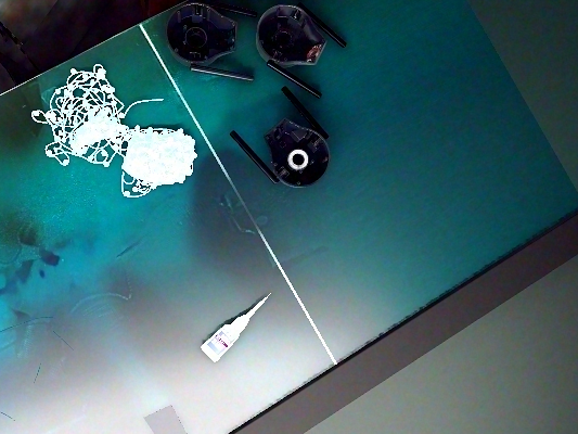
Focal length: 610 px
Question: How much distance lies between the white glue bottle at column 231, row 331 and the black housing at column 320, row 162, point to point? Report lengths in meters.
Answer: About 0.38 m apart.

Question: Quick one: depth of the black housing at column 320, row 162? Report lengths in meters.
Answer: Depth: 1.25 m.

Question: Report the depth value at pixel column 332, row 335. Report lengths in meters.
Answer: Depth: 1.24 m.

Question: What depth would a depth sensor at the camera report for the white glue bottle at column 231, row 331? Report lengths in meters.
Answer: Close to 1.19 m.

Question: How far is pixel column 193, row 421 away from pixel column 181, row 307? Report lengths in meters.
Answer: 0.22 m

Question: I want to know how far pixel column 181, row 307 is from the camera. Report lengths in meters.
Answer: The depth is 1.20 m.

